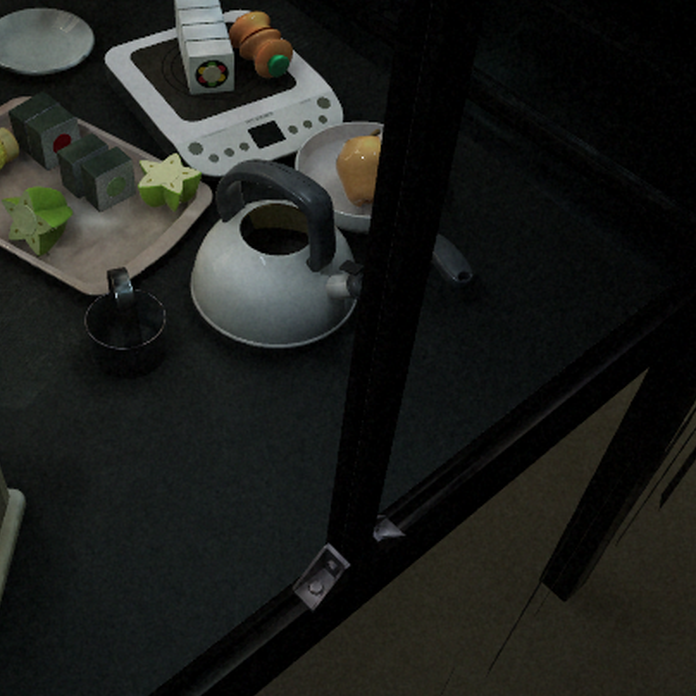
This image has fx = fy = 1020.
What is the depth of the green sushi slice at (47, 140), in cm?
86.0
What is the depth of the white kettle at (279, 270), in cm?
74.0
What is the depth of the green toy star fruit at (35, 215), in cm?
76.1
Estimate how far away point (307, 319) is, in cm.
72.9
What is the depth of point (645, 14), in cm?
97.9
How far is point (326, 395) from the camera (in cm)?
73.3
